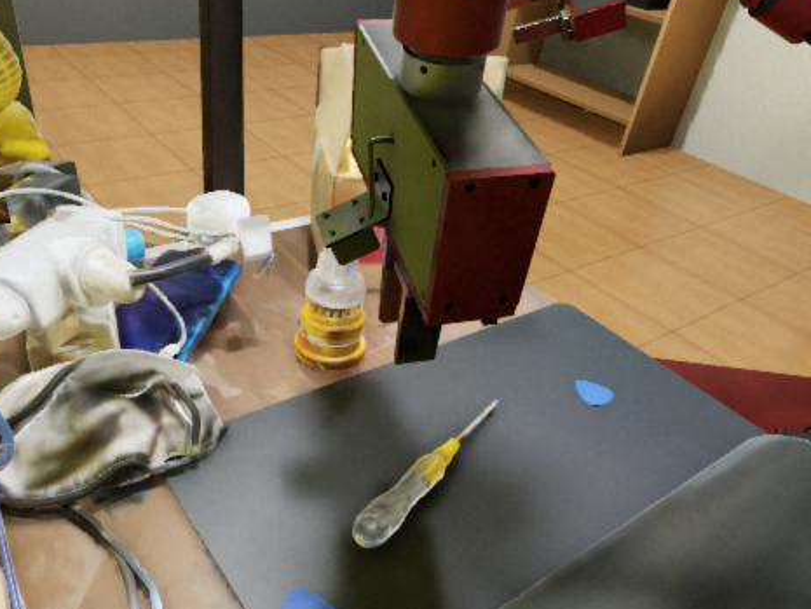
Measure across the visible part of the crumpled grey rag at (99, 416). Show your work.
Physical span: about 8.2 cm
Edges: (81, 358), (121, 486)
Span in the image = sqrt((121 - 81)^2 + (486 - 358)^2) = 134 px
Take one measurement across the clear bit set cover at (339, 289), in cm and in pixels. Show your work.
Physical span: about 4.3 cm
Edges: (305, 285), (364, 292)
Span in the image = sqrt((364 - 305)^2 + (292 - 285)^2) = 59 px
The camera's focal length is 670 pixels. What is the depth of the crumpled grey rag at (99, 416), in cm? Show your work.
Distance = focal length * physical span / span in the image = 670 * 8.2 / 134 = 41.0 cm
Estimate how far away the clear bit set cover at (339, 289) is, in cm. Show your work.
Distance = focal length * physical span / span in the image = 670 * 4.3 / 59 = 48.8 cm
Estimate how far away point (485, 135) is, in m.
0.27
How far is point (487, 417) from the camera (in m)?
0.49
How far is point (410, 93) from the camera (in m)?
0.29
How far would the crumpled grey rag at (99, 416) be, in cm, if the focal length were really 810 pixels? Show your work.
Distance = focal length * physical span / span in the image = 810 * 8.2 / 134 = 49.6 cm
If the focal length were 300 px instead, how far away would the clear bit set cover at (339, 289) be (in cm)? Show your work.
Distance = focal length * physical span / span in the image = 300 * 4.3 / 59 = 21.9 cm
